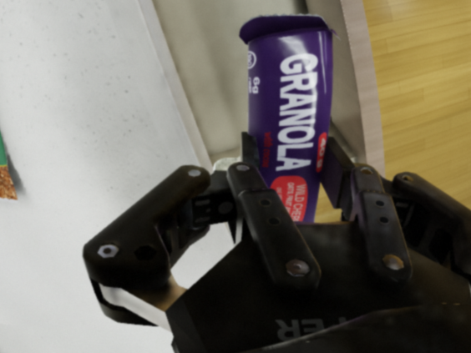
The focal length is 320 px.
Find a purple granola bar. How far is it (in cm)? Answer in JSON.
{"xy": [301, 128], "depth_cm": 14.8}
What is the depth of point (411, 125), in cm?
118.0
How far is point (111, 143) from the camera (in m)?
0.219
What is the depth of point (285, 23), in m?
0.142
